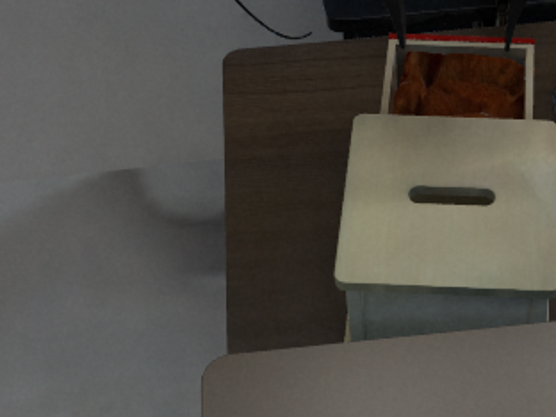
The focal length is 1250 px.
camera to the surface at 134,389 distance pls 5.7 feet
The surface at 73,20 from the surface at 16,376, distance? 2.4 feet
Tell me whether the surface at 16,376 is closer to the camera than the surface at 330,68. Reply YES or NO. NO
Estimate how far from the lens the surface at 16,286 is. 6.2 feet
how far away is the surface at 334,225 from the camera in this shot 3.2 feet
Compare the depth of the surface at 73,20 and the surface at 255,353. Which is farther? the surface at 73,20
